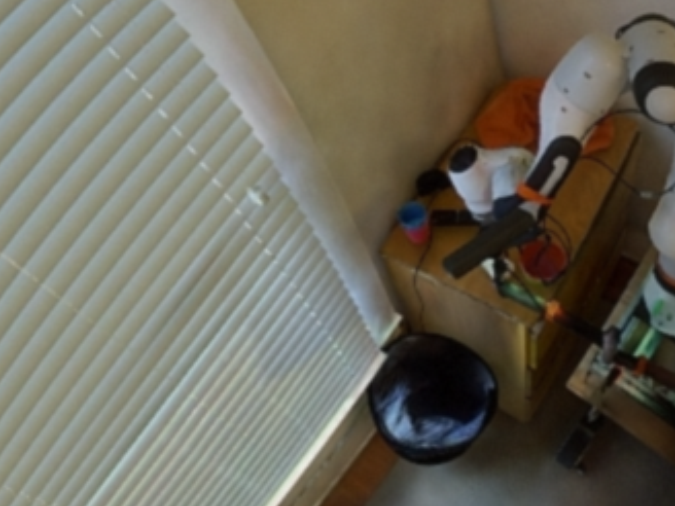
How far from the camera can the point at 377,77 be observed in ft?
4.550

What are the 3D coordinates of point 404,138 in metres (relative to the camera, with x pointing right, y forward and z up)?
(0.190, 1.570, 0.316)

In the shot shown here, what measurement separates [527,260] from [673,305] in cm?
40.4

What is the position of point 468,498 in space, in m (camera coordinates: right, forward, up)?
(0.489, 1.853, -0.826)

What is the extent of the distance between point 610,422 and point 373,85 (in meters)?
1.398

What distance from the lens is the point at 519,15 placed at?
5.530ft

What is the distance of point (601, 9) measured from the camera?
4.790 ft

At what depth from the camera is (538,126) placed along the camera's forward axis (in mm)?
1675

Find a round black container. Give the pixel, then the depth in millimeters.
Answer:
(420, 420), 1661 millimeters

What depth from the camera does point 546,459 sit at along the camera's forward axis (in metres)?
1.853

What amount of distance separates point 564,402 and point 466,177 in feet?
3.973

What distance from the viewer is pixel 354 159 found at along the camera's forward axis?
1424 mm

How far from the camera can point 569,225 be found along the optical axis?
1485 millimetres

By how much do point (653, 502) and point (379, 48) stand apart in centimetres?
164.3

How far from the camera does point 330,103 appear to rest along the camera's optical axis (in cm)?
128.3
